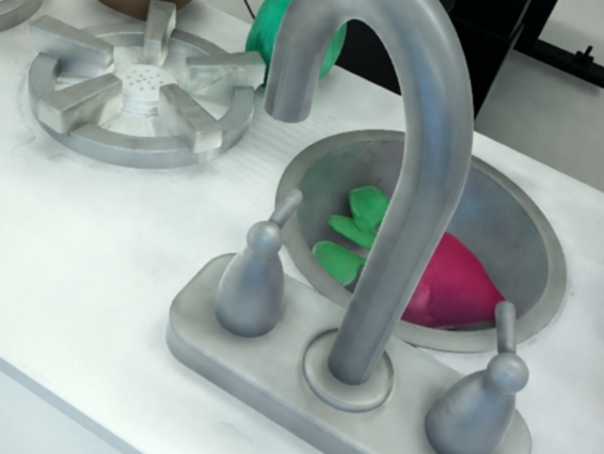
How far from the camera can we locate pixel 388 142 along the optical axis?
40.8cm

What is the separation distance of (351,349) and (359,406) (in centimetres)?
2.6

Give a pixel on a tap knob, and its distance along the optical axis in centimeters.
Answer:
(488, 397), 22.7 centimeters

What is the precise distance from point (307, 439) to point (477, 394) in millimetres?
70

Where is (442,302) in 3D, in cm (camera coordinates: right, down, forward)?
(7.6, 4.1, 35.3)

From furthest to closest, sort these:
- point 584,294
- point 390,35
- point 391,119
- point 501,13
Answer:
point 501,13 > point 391,119 > point 584,294 > point 390,35

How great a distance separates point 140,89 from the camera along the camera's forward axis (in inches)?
14.74

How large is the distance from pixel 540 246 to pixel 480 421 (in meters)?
0.169

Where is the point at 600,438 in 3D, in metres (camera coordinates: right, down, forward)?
(0.132, 0.094, 0.289)

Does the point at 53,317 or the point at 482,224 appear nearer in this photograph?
the point at 53,317

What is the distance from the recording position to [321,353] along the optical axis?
0.265m

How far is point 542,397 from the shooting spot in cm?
29.7

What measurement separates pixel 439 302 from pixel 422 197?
0.177 m

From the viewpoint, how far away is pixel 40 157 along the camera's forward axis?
1.100 feet

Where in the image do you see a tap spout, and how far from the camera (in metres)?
(398,26), 0.177 metres

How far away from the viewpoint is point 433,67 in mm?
174

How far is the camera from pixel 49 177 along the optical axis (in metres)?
0.327

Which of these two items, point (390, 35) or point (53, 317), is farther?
point (53, 317)

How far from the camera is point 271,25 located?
395mm
